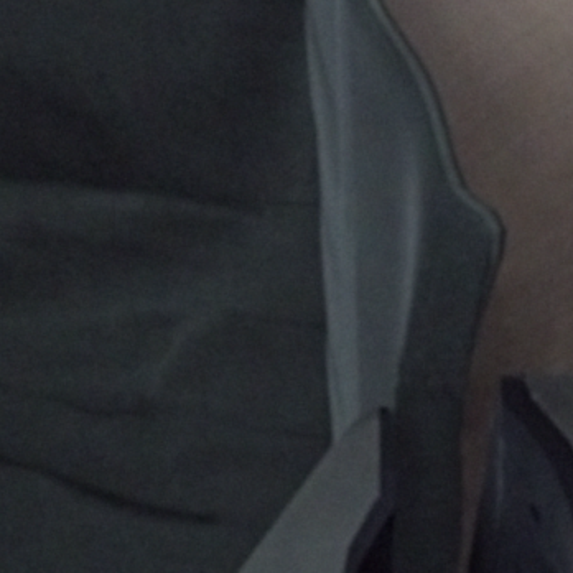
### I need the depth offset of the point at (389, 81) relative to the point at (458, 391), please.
47 millimeters

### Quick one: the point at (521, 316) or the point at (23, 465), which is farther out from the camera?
the point at (23, 465)

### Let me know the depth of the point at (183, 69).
345 millimeters

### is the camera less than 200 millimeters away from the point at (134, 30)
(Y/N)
N

